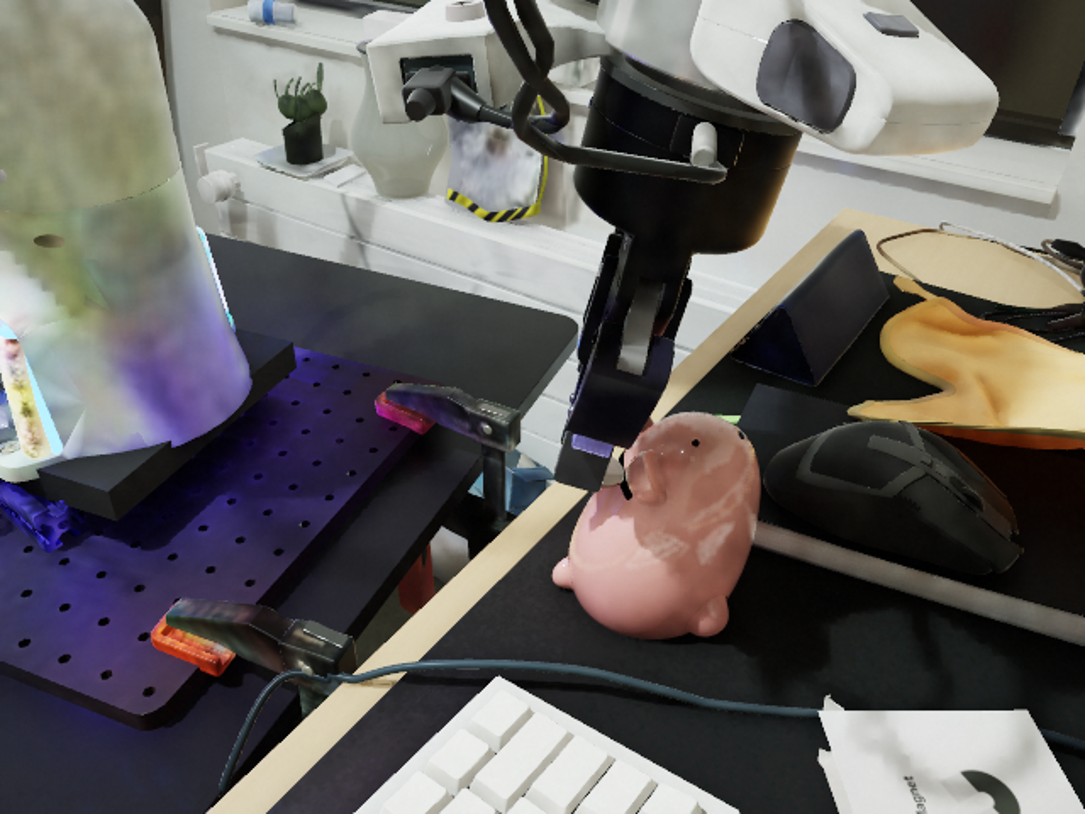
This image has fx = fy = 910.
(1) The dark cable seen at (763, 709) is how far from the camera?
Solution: 39.6 cm
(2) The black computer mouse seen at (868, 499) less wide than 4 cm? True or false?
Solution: false
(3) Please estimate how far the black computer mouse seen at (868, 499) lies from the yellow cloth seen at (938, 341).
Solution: 26.9 cm
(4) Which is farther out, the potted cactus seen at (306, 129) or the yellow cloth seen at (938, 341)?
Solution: the potted cactus
